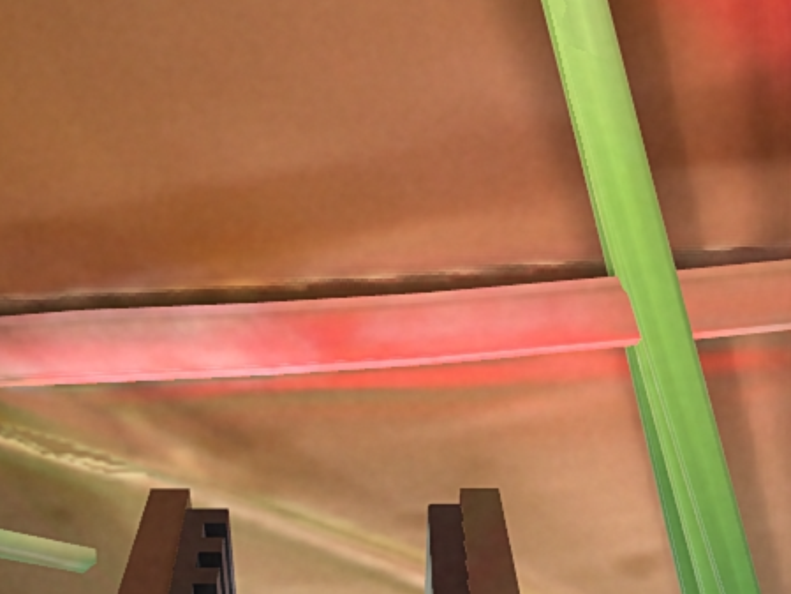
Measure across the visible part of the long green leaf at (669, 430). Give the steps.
Real size ≈ 1.0 cm
Edges: (645, 436), (715, 419)
Apparent size = sqrt((715 - 645)^2 + (436 - 419)^2) = 72 px
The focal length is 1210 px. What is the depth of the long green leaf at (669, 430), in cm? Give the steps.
Distance from the camera = focal length * real size / apparent size = 1210 * 1.0 / 72 = 16.8 cm
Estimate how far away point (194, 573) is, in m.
0.102
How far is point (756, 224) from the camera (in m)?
0.140
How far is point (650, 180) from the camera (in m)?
0.132
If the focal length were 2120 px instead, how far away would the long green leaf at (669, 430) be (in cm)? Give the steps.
Distance from the camera = focal length * real size / apparent size = 2120 * 1.0 / 72 = 29.4 cm
